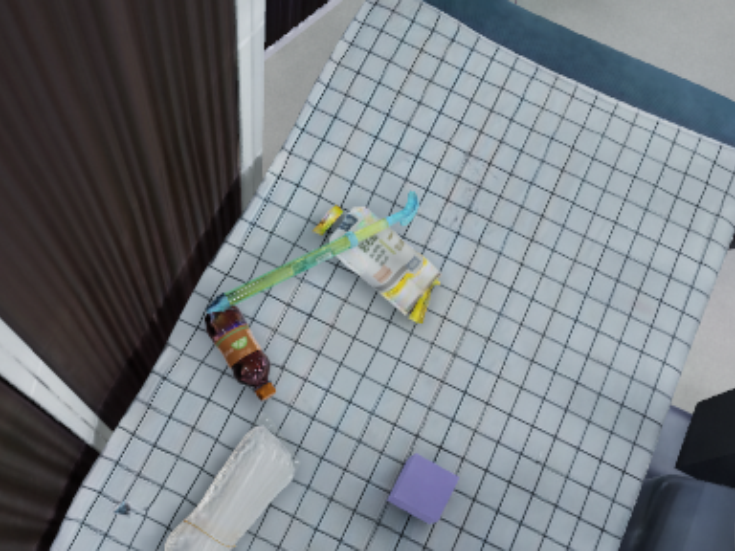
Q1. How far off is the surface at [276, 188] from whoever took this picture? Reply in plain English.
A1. Roughly 1.43 meters.

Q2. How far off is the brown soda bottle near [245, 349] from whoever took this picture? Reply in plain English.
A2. Roughly 1.29 meters.

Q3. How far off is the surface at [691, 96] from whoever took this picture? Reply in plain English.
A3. Roughly 1.57 meters.

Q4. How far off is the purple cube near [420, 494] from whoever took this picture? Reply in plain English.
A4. Roughly 1.24 meters.

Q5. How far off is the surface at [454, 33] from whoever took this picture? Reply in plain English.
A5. Roughly 1.56 meters.

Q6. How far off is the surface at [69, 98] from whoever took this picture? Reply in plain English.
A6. Roughly 0.76 meters.

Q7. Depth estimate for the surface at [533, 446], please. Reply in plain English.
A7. Around 1.35 meters.

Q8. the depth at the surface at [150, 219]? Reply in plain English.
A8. It's roughly 1.14 meters from the lens.

